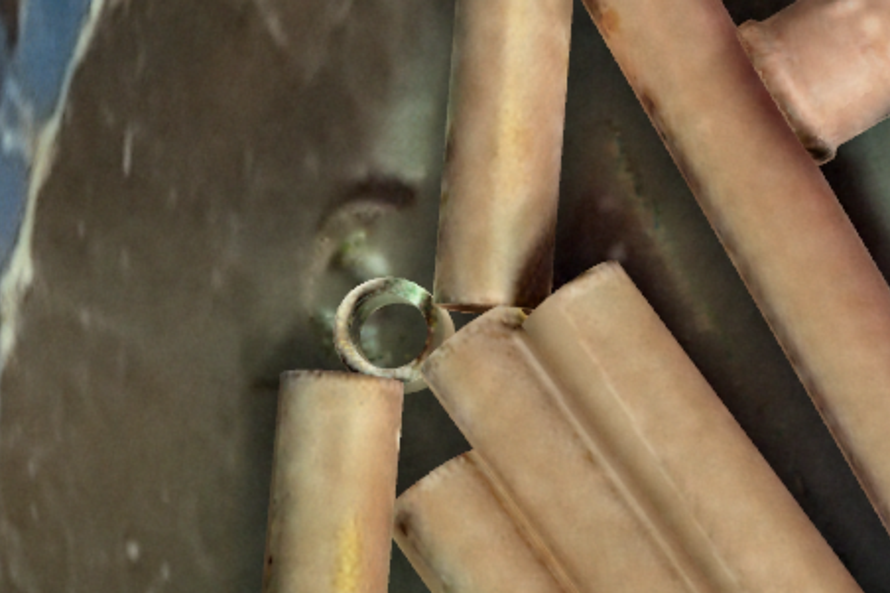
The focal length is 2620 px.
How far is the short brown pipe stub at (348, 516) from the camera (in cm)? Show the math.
Real size: about 2.0 cm
Edge pixels: (268, 509), (393, 520)
Size in pixels = sqrt((393 - 268)^2 + (520 - 509)^2) = 125 px
Depth = focal length * real size / size in pixels = 2620 * 2.0 / 125 = 41.9 cm
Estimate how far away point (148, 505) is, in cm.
39.8
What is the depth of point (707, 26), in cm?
41.7
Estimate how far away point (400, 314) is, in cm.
44.1
